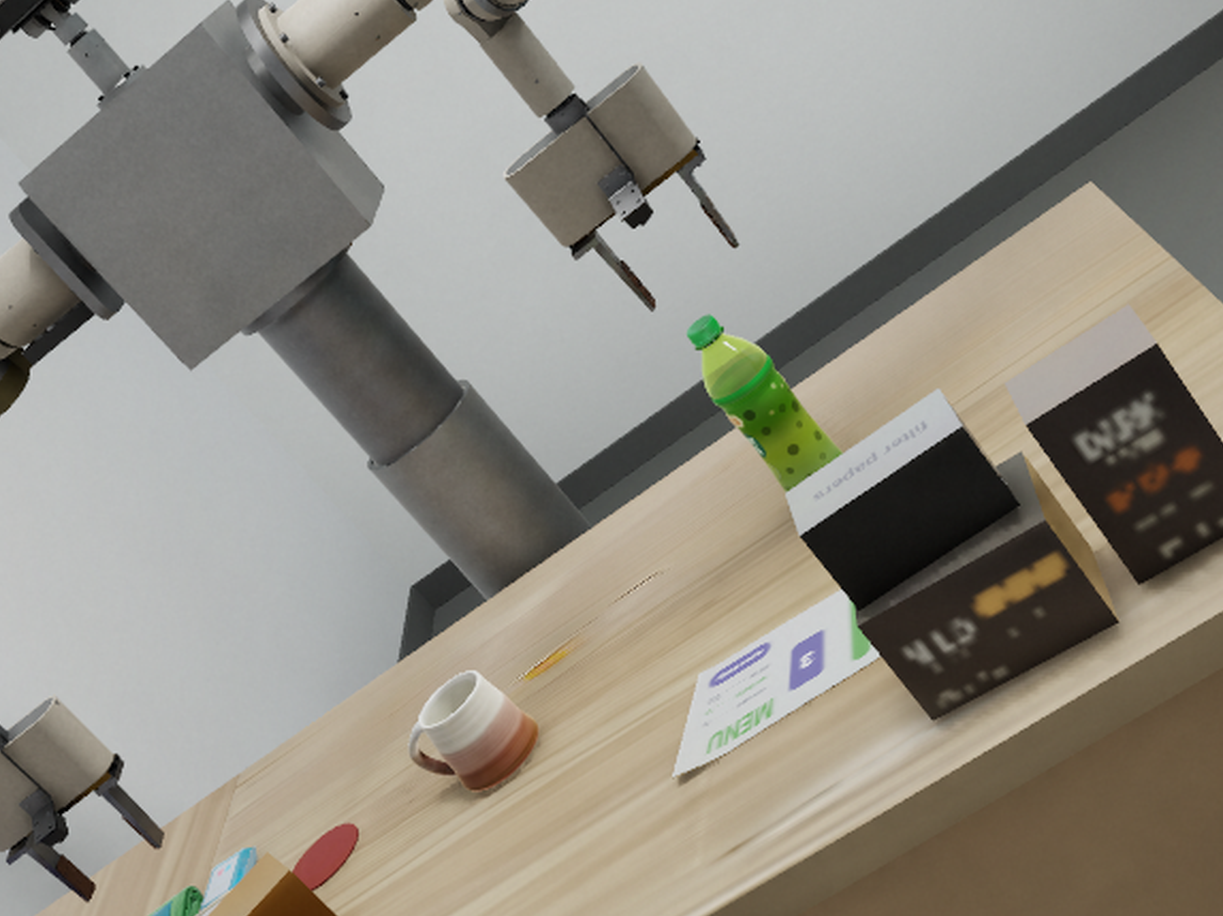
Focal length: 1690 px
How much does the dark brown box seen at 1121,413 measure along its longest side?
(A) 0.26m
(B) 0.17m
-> B
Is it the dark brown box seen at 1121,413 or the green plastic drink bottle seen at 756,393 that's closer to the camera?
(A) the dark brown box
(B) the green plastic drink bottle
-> A
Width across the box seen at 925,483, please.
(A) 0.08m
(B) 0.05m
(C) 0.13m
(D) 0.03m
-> C
